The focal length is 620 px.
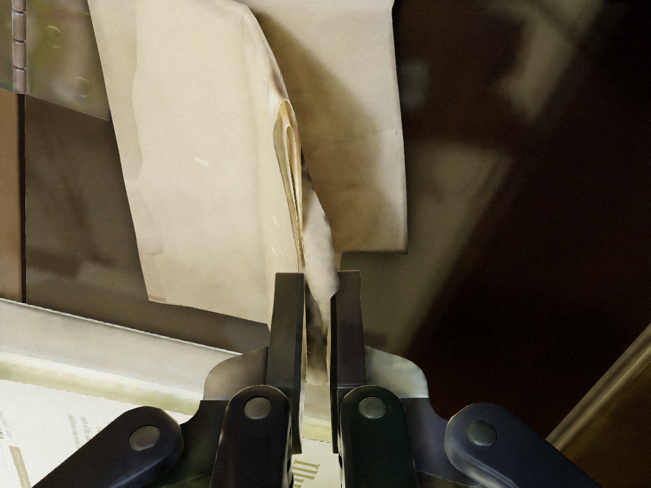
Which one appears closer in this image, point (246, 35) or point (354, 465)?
point (354, 465)

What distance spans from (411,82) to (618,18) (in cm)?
5.4

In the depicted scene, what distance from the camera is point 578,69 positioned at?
167 mm

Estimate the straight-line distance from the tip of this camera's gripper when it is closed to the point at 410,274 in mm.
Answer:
69

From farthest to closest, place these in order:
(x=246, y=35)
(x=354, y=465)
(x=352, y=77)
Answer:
(x=352, y=77) → (x=246, y=35) → (x=354, y=465)

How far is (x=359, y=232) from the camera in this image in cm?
20.3

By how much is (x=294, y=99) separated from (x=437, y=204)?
2.23 inches

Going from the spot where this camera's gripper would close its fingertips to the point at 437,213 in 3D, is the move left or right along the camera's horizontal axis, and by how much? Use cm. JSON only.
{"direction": "right", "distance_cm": 3.8}

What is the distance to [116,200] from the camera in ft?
0.698

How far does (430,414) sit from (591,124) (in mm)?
104

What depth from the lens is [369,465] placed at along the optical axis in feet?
0.334

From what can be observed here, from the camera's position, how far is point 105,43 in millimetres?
173

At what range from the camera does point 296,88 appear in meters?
0.177

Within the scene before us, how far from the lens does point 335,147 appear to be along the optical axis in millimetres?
187

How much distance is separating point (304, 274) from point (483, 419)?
0.056 meters

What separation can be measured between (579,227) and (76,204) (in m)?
0.168

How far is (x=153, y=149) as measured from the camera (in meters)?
0.192

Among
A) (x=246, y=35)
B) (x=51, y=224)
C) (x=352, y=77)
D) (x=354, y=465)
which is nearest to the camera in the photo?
(x=354, y=465)

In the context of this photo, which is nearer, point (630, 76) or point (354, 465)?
point (354, 465)

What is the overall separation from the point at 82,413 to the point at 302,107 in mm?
151

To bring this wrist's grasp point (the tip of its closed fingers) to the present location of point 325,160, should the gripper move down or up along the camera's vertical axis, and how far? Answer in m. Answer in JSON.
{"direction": "up", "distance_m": 0.040}

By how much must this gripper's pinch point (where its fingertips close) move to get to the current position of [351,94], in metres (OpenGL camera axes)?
(0.009, 0.057, -0.020)

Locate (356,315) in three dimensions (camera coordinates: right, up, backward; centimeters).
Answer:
(0.7, -1.6, -13.5)

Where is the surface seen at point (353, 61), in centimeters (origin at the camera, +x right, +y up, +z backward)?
(0.8, 5.0, -16.9)

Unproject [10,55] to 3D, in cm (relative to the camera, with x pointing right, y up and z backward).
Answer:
(-9.4, 5.6, -18.5)

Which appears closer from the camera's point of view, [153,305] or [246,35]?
[246,35]

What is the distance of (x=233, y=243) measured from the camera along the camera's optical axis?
0.204 m
